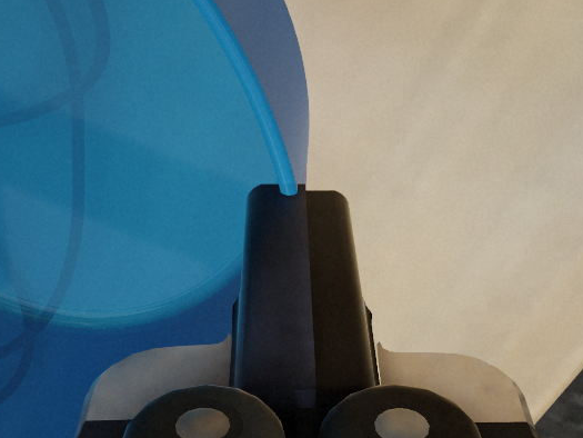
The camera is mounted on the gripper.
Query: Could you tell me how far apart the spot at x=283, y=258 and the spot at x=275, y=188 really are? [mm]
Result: 14
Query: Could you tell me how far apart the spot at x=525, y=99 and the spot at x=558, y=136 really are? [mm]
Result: 15
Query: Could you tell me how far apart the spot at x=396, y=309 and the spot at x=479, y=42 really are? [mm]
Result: 94
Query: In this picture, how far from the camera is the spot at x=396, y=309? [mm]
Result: 324
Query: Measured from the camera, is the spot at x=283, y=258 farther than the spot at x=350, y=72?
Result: No.
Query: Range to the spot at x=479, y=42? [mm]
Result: 275
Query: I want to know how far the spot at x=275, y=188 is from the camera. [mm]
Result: 106
